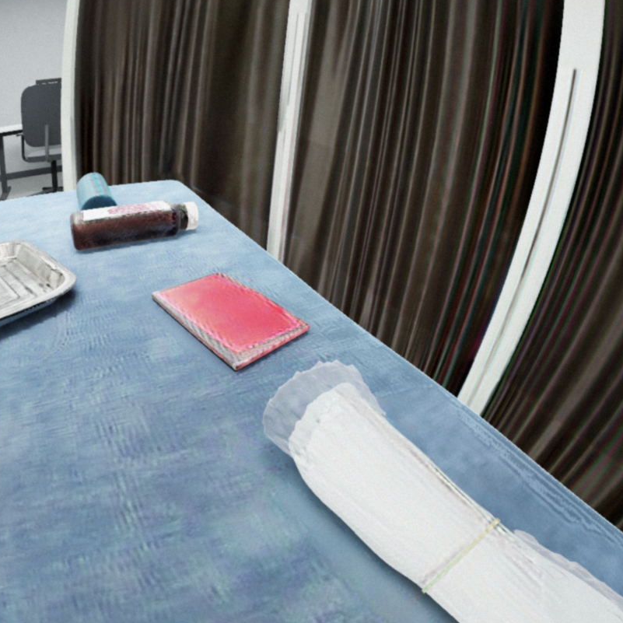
What's the z-distance of the red flat box seen at (227, 334) from the camera?
Answer: By my estimate, the red flat box seen at (227, 334) is 0.286 metres from the camera.
Estimate the camera's range to point (309, 520).
Answer: The camera is separated from point (309, 520) by 0.171 metres.
Check the photo: how much farther is point (23, 218) than point (339, 342)?
Answer: Relative to point (339, 342), point (23, 218) is further back by 0.170 metres.
i need the depth for the dark brown bottle seen at (166, 218)
Answer: Along the camera's viewing axis, the dark brown bottle seen at (166, 218) is 0.435 metres out.
What's the distance to point (193, 277) from the camera position?
Answer: Point (193, 277) has a depth from the camera of 0.373 metres.
Point (594, 516) vs point (211, 289), which is nearer the lens?
Answer: Weighing point (594, 516) against point (211, 289) for camera distance, the nearer is point (594, 516).
What is the true 3D distance from the dark brown bottle seen at (166, 218) to the red flat box seen at (227, 334)?
Answer: Measured in 3D, the distance from the dark brown bottle seen at (166, 218) to the red flat box seen at (227, 334) is 0.225 metres.
Looking at this photo, what's the depth of point (101, 552)?
Answer: In this image, the depth of point (101, 552) is roughly 0.134 metres.
